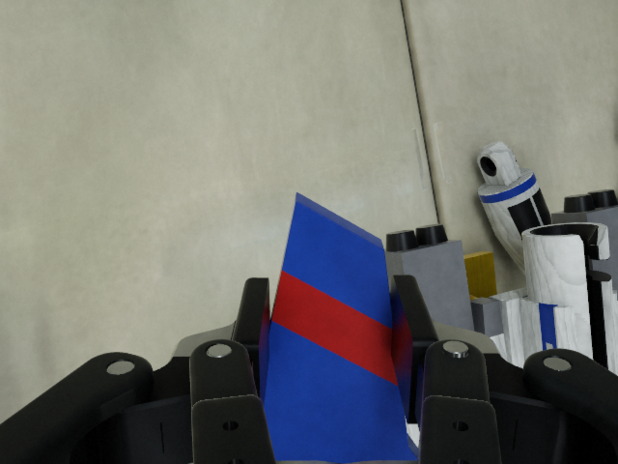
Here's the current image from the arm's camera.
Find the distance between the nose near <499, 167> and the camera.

38.7 cm or so.

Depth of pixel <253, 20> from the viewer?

Looks like 35.0 cm.

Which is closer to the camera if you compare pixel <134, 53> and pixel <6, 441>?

Pixel <6, 441> is nearer the lens.

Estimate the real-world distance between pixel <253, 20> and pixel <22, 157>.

I'd say 14.1 cm.

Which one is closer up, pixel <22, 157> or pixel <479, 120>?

Pixel <22, 157>, it seems.

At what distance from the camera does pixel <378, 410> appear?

Roughly 17.8 cm.

